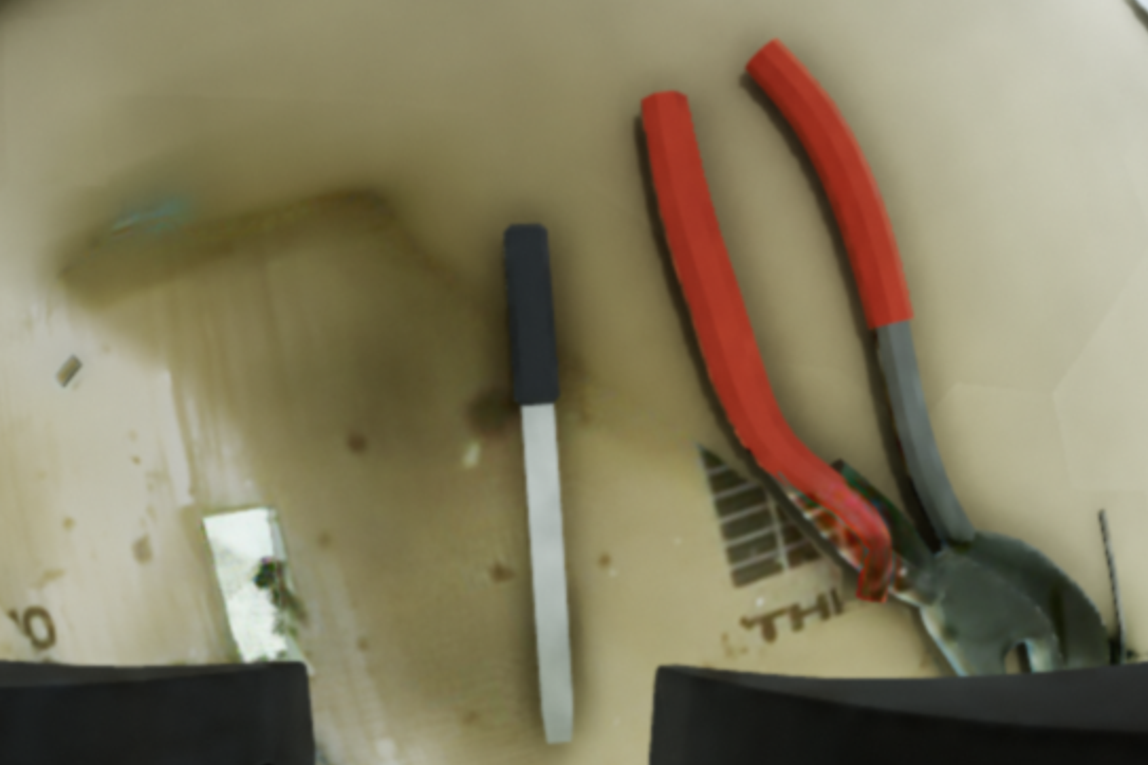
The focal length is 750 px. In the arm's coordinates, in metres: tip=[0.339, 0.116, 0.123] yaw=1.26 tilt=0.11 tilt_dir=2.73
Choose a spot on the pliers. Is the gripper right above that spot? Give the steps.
Pliers: at (977, 580)
Spot straight below the gripper: (490, 585)
Offset right in the picture ~ 0.110 m
Offset up in the picture ~ -0.003 m
Picture right, in the arm's axes = (cos(yaw), sin(yaw)) = (cos(1.26), sin(1.26)) = (0.306, 0.952)
Picture up, in the arm's axes = (-sin(yaw), cos(yaw)) = (-0.952, 0.306)
Move = offset right * picture right + offset up * picture up = 0.110 * (0.306, 0.952) + (-0.003) * (-0.952, 0.306) = (0.037, 0.104) m
Target = tip + move = (0.339, 0.116) + (0.037, 0.104) = (0.376, 0.220) m
Distance to move = sqrt(0.037**2 + 0.104**2) = 0.110 m
Lined up (within 0.02 m)? 0.110 >= 0.02, so no
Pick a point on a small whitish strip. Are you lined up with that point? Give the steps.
Small whitish strip: at (250, 550)
Spot straight below the gripper: (490, 585)
Offset right in the picture ~ -0.051 m
Offset up in the picture ~ 0.007 m
Picture right, in the arm's axes = (cos(yaw), sin(yaw)) = (cos(1.26), sin(1.26)) = (0.306, 0.952)
Picture up, in the arm's axes = (-sin(yaw), cos(yaw)) = (-0.952, 0.306)
Move = offset right * picture right + offset up * picture up = -0.051 * (0.306, 0.952) + 0.007 * (-0.952, 0.306) = (-0.022, -0.046) m
Target = tip + move = (0.339, 0.116) + (-0.022, -0.046) = (0.317, 0.070) m
Distance to move = sqrt((-0.022)**2 + (-0.046)**2) = 0.051 m
Lined up (within 0.02 m)? 0.051 >= 0.02, so no
